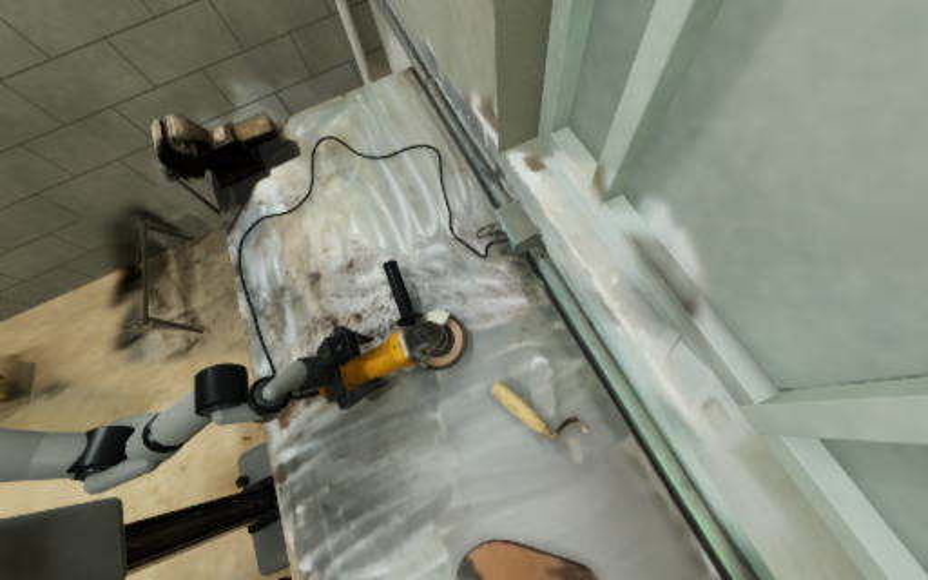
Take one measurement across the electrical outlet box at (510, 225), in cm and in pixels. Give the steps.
True span: about 10.9 cm
Opposite edges: (500, 207), (526, 251)
Span in the image = sqrt((526 - 500)^2 + (251 - 207)^2) = 51 px
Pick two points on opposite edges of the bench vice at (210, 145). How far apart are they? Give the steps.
True span: about 13.7 cm
Opposite edges: (197, 160), (233, 123)
Span in the image = sqrt((233 - 197)^2 + (160 - 123)^2) = 52 px
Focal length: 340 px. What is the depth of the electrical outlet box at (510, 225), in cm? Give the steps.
Depth = focal length * true span / span in the image = 340 * 10.9 / 51 = 72.7 cm
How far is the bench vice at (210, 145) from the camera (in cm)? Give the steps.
Depth = focal length * true span / span in the image = 340 * 13.7 / 52 = 89.6 cm
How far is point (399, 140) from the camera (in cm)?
95.5
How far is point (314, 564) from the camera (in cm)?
61.2
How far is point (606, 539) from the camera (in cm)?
57.5
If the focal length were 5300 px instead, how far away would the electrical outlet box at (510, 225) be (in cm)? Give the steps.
Depth = focal length * true span / span in the image = 5300 * 10.9 / 51 = 1132.7 cm
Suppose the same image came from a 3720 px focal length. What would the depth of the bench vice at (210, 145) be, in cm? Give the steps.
Depth = focal length * true span / span in the image = 3720 * 13.7 / 52 = 980.1 cm
